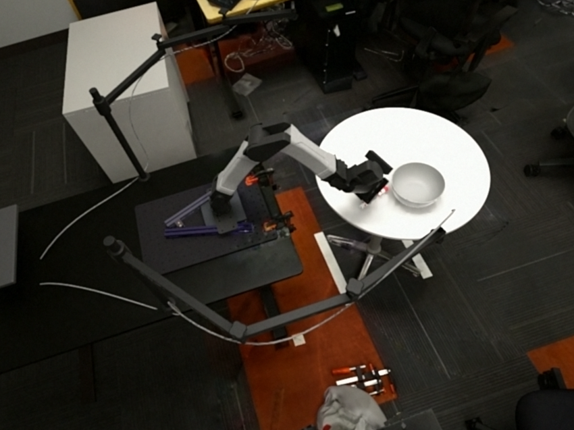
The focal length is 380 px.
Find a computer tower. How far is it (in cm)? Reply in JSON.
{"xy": [333, 11], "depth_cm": 228.2}
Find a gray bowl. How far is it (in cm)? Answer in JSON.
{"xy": [421, 188], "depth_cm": 132.4}
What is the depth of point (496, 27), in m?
1.812
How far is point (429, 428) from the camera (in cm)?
95.1
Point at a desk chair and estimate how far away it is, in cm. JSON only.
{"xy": [421, 6], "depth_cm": 206.4}
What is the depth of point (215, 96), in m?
2.796
